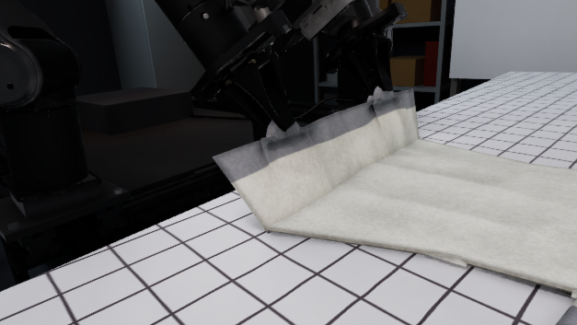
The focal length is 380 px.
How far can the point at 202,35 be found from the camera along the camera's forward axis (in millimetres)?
345

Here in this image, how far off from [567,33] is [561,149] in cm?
98.6

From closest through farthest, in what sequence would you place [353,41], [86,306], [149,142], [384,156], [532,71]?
[86,306] < [384,156] < [353,41] < [149,142] < [532,71]

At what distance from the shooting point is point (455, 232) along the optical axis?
12.51 inches

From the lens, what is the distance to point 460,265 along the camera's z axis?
282mm

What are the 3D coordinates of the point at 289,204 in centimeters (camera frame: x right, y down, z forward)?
(0.1, 4.0, 36.1)

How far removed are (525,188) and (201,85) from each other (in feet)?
1.17

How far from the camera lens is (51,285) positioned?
0.28m

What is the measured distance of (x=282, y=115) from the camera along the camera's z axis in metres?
0.38

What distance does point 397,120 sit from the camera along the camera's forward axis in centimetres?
53.6

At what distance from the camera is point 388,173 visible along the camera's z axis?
0.45 m

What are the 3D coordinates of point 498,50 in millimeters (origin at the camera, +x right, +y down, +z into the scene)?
(769, -412, 1383)

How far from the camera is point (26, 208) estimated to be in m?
0.38

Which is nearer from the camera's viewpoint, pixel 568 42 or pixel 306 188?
pixel 306 188

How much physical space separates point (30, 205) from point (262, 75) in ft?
0.88

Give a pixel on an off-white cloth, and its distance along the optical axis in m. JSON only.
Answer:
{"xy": [450, 209], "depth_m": 0.358}

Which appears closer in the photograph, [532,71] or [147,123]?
[147,123]

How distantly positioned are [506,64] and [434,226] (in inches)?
51.58
